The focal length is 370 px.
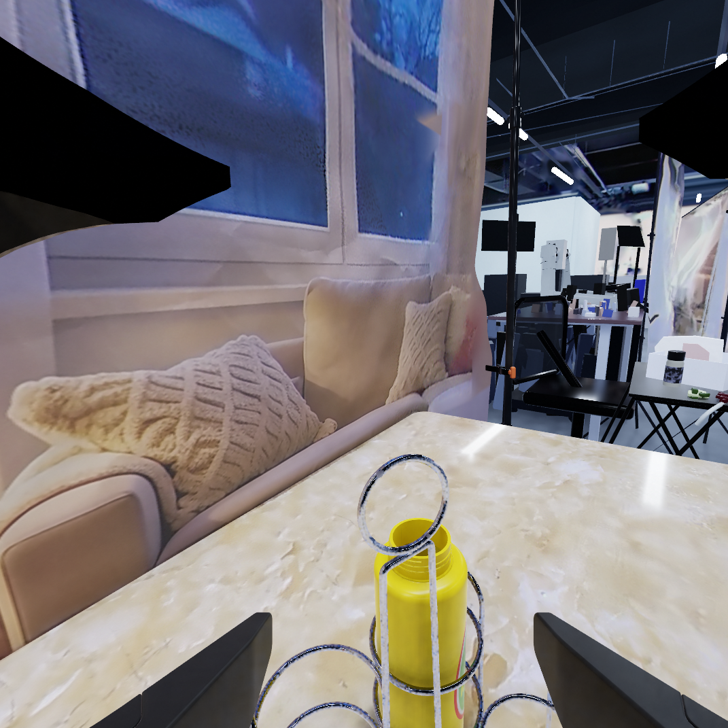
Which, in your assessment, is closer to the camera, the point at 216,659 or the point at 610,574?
the point at 216,659

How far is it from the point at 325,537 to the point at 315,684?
0.145 m

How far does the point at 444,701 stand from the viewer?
174 millimetres

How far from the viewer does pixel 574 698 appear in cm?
7.3

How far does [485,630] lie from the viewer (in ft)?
0.868

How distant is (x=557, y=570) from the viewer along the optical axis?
314mm

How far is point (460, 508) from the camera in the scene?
0.414m

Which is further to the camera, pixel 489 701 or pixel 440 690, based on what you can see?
pixel 489 701

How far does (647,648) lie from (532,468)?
0.258 metres

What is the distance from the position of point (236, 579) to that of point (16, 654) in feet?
0.483

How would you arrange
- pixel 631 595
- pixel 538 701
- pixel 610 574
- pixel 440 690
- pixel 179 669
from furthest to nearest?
pixel 610 574
pixel 631 595
pixel 538 701
pixel 440 690
pixel 179 669

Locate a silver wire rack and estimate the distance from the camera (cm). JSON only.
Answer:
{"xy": [379, 670], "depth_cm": 17.4}

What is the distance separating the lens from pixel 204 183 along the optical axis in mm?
16

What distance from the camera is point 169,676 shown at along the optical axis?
0.070 meters

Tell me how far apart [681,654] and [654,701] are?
0.283 meters

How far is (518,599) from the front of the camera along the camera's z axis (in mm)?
289

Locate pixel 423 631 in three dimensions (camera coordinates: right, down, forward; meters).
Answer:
(0.028, 0.121, 0.163)

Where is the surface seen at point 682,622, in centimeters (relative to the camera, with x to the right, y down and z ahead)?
(23.9, 19.4, 25.7)
